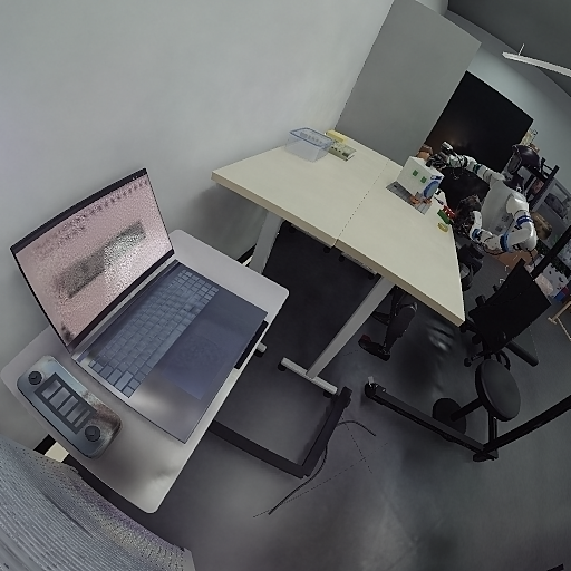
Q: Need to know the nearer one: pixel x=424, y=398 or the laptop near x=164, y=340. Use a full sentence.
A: In the comparison between pixel x=424, y=398 and the laptop near x=164, y=340, the closer to the camera is the laptop near x=164, y=340.
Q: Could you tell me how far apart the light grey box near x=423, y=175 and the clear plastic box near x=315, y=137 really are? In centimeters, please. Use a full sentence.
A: A string stretched from the light grey box near x=423, y=175 to the clear plastic box near x=315, y=137 would measure 46.3 cm.
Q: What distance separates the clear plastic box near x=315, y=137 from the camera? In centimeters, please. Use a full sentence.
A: The estimated depth of the clear plastic box near x=315, y=137 from the camera is 107.7 cm.
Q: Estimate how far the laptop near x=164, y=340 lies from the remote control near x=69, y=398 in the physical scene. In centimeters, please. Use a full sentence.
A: The distance separating the remote control near x=69, y=398 and the laptop near x=164, y=340 is roughly 22.7 cm.
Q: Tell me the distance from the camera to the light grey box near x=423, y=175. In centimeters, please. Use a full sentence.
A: Seen from the camera, the light grey box near x=423, y=175 lies at a depth of 105.3 cm.
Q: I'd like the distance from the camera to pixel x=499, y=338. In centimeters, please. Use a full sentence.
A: From where the picture was taken, pixel x=499, y=338 is about 150.0 cm away.
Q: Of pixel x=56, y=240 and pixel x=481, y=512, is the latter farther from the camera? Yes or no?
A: Yes.
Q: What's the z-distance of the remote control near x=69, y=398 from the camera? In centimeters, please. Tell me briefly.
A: The depth of the remote control near x=69, y=398 is 39.5 cm.
